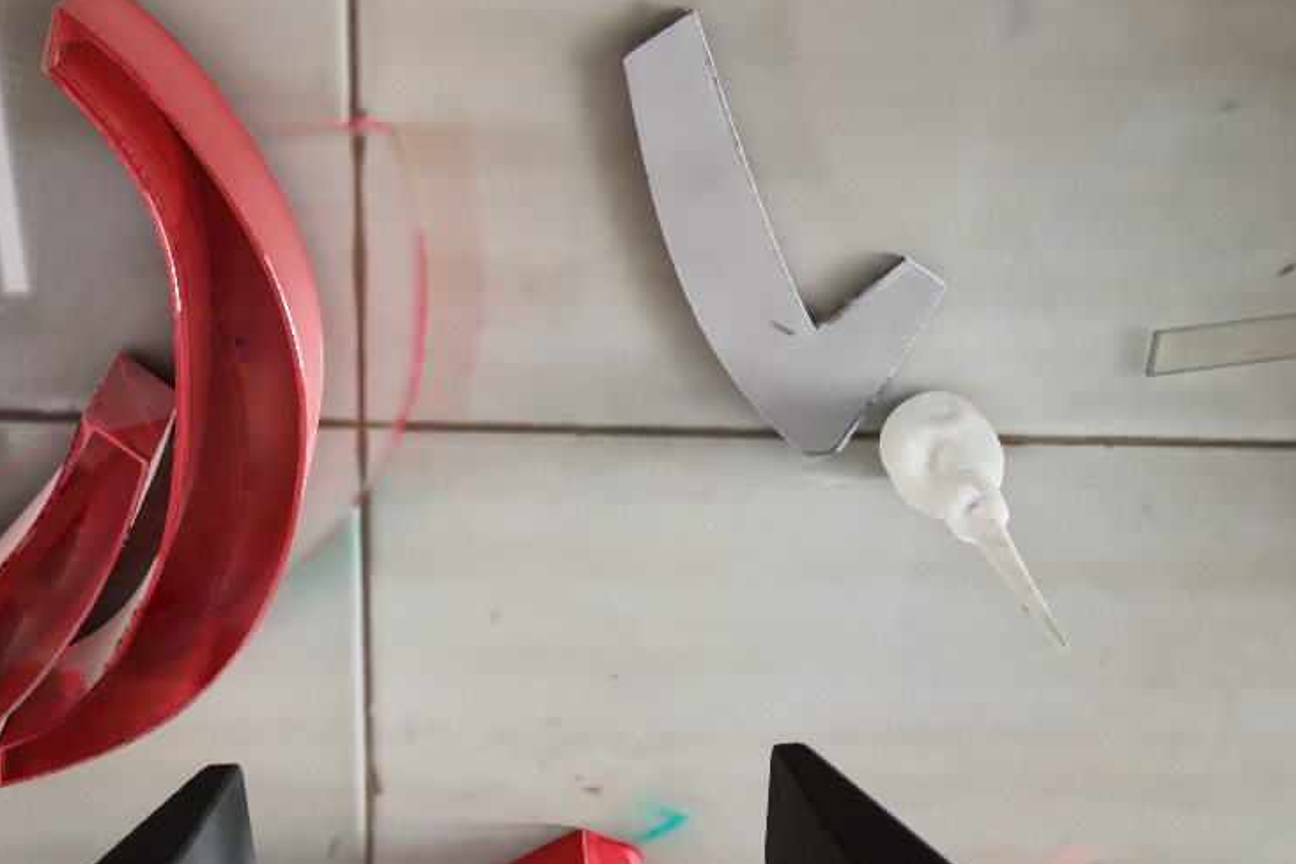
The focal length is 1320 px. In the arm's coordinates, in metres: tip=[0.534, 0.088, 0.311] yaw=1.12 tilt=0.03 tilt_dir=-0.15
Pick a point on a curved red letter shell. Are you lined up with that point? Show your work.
Curved red letter shell: pixel (101, 55)
Spot straight below the gripper: (487, 79)
Gap right in the image ≈ -0.100 m
Gap up in the image ≈ 0.012 m
Image right, in the arm's axes = (cos(yaw), sin(yaw)) = (cos(1.12), sin(1.12)) = (0.436, 0.900)
Image up, in the arm's axes = (-sin(yaw), cos(yaw)) = (-0.900, 0.436)
Move = gap right * image right + gap up * image up = -0.100 * (0.436, 0.900) + 0.012 * (-0.900, 0.436) = (-0.054, -0.085) m
Goal = tip + move = (0.534, 0.088) + (-0.054, -0.085) = (0.480, 0.003) m
Distance to move = sqrt((-0.054)^2 + (-0.085)^2) = 0.101 m
Lined up (within 0.02 m)? 0.101 >= 0.02, so no
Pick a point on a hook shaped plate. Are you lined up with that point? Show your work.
Hook shaped plate: pixel (698, 162)
Spot straight below the gripper: (487, 79)
Gap right in the image ≈ 0.058 m
Gap up in the image ≈ -0.024 m
Image right, in the arm's axes = (cos(yaw), sin(yaw)) = (cos(1.12), sin(1.12)) = (0.436, 0.900)
Image up, in the arm's axes = (-sin(yaw), cos(yaw)) = (-0.900, 0.436)
Move = gap right * image right + gap up * image up = 0.058 * (0.436, 0.900) + (-0.024) * (-0.900, 0.436) = (0.047, 0.042) m
Goal = tip + move = (0.534, 0.088) + (0.047, 0.042) = (0.581, 0.130) m
Distance to move = sqrt(0.047^2 + 0.042^2) = 0.063 m
Lined up (within 0.02 m)? 0.063 >= 0.02, so no
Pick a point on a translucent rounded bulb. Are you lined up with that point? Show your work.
Translucent rounded bulb: pixel (939, 429)
Spot straight below the gripper: (487, 79)
Gap right in the image ≈ 0.129 m
Gap up in the image ≈ -0.101 m
Image right, in the arm's axes = (cos(yaw), sin(yaw)) = (cos(1.12), sin(1.12)) = (0.436, 0.900)
Image up, in the arm's axes = (-sin(yaw), cos(yaw)) = (-0.900, 0.436)
Move = gap right * image right + gap up * image up = 0.129 * (0.436, 0.900) + (-0.101) * (-0.900, 0.436) = (0.147, 0.072) m
Goal = tip + move = (0.534, 0.088) + (0.147, 0.072) = (0.681, 0.160) m
Distance to move = sqrt(0.147^2 + 0.072^2) = 0.164 m
Lined up (within 0.02 m)? 0.164 >= 0.02, so no
